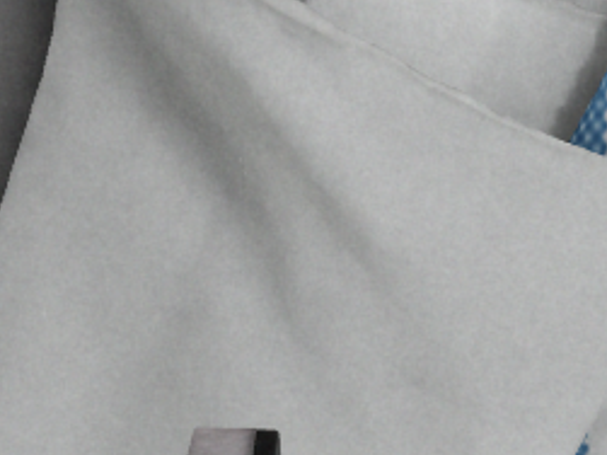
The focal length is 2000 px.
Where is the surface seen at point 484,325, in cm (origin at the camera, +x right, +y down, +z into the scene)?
(2.7, 1.4, 29.4)

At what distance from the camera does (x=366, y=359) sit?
303mm

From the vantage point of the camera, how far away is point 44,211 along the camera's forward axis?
0.317 m

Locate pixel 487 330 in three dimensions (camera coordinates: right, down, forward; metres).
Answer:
(0.027, 0.015, 0.294)

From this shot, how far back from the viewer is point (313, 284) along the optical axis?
0.297 m

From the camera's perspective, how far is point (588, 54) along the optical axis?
31.3 cm

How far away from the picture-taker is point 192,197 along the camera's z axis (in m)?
0.306

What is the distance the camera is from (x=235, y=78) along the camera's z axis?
27.4 cm

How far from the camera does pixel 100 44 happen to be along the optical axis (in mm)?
305

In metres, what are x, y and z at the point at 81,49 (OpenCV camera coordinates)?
(-0.034, -0.027, 0.307)

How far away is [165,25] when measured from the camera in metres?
0.279

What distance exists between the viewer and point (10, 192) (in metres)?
0.320
